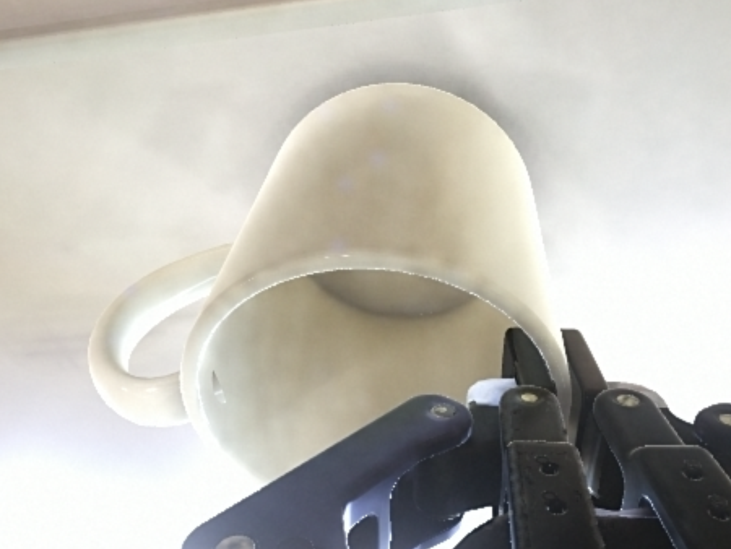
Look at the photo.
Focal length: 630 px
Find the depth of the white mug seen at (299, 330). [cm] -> Depth: 21.3cm.
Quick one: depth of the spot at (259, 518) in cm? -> The spot at (259, 518) sits about 9.0cm away.
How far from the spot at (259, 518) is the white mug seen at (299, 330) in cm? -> It's about 12.5cm.
